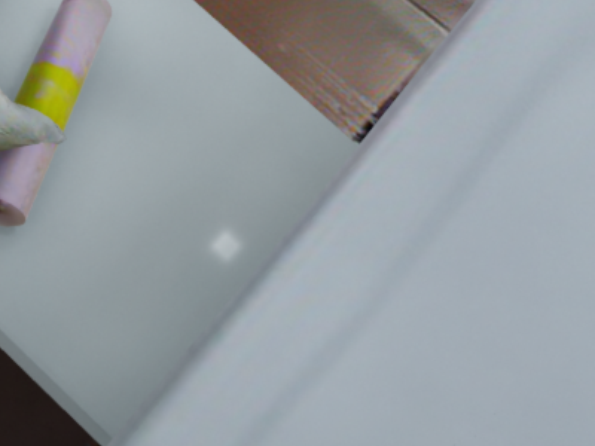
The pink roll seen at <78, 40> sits forty centimetres from the camera.
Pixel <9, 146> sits thirty-five centimetres from the camera.
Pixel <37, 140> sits thirty-seven centimetres from the camera.
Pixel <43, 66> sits thirty-nine centimetres from the camera.
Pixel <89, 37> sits forty-one centimetres from the camera.
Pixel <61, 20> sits forty centimetres from the camera.
